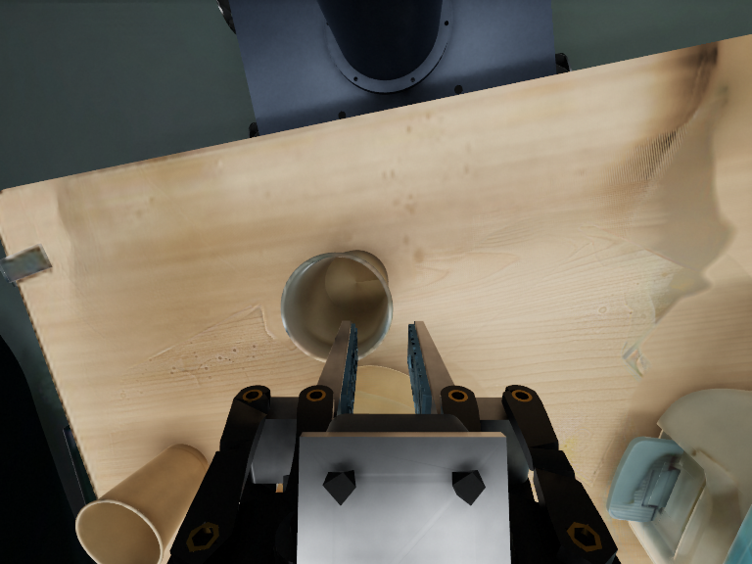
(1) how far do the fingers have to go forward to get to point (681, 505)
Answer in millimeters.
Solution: 41
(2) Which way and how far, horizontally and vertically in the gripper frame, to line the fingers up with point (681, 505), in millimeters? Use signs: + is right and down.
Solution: 226, 158
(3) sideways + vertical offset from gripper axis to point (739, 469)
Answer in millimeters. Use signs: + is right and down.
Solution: 226, 97
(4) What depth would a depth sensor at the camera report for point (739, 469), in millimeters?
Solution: 226
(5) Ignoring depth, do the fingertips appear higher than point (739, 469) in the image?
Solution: yes
